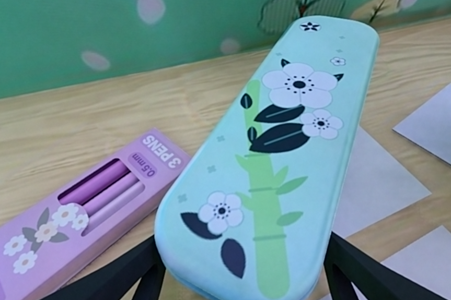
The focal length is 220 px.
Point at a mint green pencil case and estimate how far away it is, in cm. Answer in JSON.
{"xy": [264, 231], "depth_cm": 8.5}
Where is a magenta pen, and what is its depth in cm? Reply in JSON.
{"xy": [92, 187], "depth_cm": 16.5}
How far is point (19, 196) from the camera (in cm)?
17.9
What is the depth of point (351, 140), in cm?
11.1
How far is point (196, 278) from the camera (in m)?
0.078
